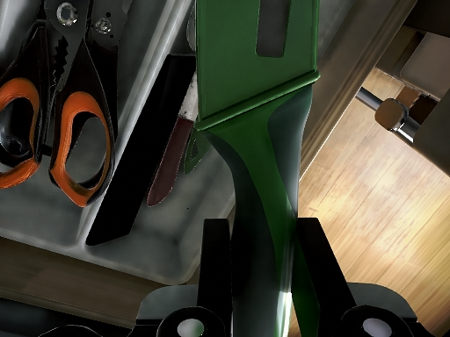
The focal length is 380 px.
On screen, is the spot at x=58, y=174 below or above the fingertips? above
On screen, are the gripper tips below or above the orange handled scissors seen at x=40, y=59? below
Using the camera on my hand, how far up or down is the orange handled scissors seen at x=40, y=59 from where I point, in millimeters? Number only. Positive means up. +39
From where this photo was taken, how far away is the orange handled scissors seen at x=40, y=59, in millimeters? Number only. 242
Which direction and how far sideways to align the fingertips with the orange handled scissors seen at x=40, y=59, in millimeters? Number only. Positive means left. +127
